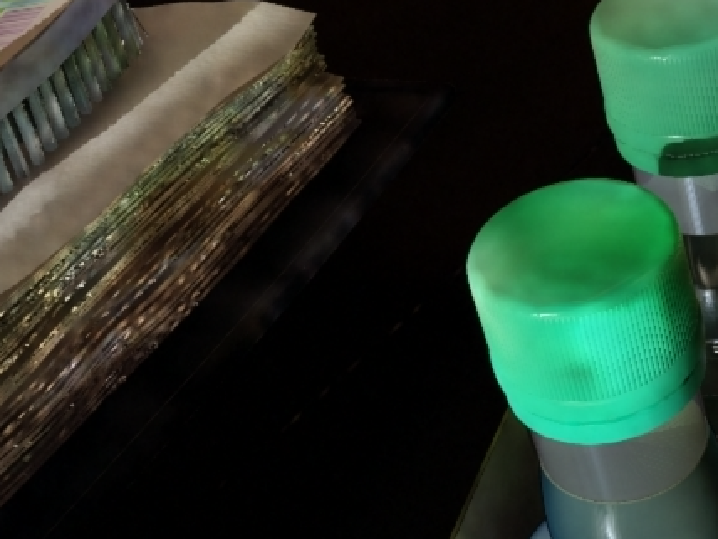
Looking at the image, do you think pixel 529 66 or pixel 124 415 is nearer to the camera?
pixel 124 415

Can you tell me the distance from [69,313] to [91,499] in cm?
4.8

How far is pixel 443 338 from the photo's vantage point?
1.399 feet

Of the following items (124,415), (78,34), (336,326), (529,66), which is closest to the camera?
(124,415)

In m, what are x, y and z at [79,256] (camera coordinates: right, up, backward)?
(-0.070, 0.003, -0.376)

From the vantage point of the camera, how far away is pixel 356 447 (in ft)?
1.321

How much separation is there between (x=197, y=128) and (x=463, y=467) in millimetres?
114

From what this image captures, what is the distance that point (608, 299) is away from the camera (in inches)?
6.43

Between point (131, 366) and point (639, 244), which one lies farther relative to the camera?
point (131, 366)

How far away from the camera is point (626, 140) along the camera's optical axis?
8.33 inches

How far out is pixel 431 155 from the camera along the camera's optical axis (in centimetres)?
50.0

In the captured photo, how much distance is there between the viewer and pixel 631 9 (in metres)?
0.208

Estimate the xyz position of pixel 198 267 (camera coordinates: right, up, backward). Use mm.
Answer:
(-43, 0, -406)

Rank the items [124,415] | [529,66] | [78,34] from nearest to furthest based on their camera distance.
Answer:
[124,415]
[78,34]
[529,66]

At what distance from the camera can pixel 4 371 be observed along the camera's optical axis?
36.6cm

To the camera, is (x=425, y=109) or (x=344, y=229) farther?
(x=425, y=109)

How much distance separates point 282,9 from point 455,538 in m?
0.254

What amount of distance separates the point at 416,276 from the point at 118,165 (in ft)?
0.349

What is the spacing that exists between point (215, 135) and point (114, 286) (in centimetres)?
5.3

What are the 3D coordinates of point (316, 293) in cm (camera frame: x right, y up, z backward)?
(-1.3, -0.7, -46.0)

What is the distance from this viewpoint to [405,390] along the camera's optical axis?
414mm

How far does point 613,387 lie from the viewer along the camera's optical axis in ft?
0.557

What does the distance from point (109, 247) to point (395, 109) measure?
11.0 cm
